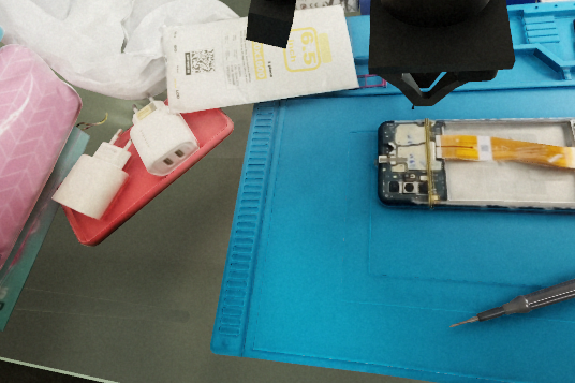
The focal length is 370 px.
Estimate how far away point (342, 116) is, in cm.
33.8
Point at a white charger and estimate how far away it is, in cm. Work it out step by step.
Position in the image: (168, 145)
Opposite edges: (136, 148), (183, 118)
Apparent size = sqrt((183 - 136)^2 + (148 - 118)^2) = 56 px
True size ≈ 4.9 cm
Depth = focal length * true size / apparent size = 370 * 4.9 / 56 = 32.4 cm
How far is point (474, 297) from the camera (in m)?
0.25
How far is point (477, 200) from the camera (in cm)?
27.7
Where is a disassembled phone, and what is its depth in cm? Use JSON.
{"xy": [482, 164], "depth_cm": 28.8}
